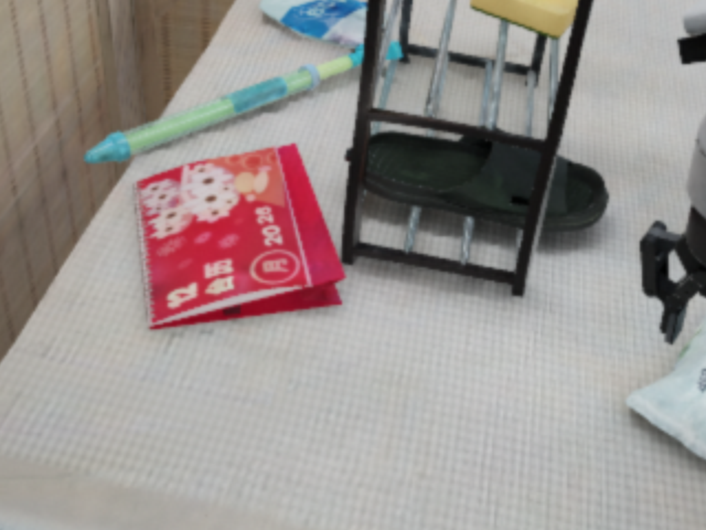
Prompt: Can I get the width of the red desk calendar seen at 245,259, in meters? Number only.
Response: 0.181

Prompt: Length of the straight line joining the red desk calendar seen at 245,259 and the shoe rack seen at 367,91, in meters? Number only.
Response: 0.198

Prompt: i need the depth for the shoe rack seen at 367,91
Use meters. Number only.
Response: 0.945

